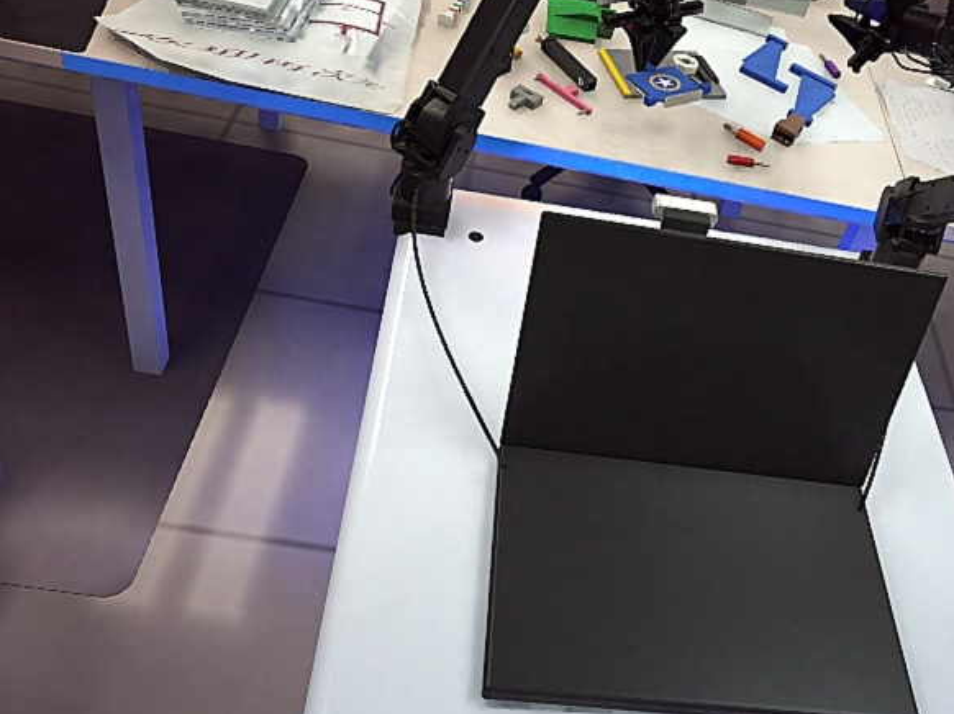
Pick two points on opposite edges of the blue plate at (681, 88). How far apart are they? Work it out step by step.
Actual size ~ 11.4 cm
Edges: (631, 82), (709, 92)
Size in the image = sqrt((709 - 631)**2 + (92 - 82)**2) = 79 px
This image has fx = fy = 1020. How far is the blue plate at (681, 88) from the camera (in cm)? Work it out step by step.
Distance from the camera = focal length * actual size / size in the image = 1020 * 11.4 / 79 = 147.2 cm
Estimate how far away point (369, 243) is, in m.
2.340
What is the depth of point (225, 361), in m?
1.999
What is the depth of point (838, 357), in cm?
97.7
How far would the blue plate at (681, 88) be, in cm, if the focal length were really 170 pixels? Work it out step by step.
Distance from the camera = focal length * actual size / size in the image = 170 * 11.4 / 79 = 24.5 cm
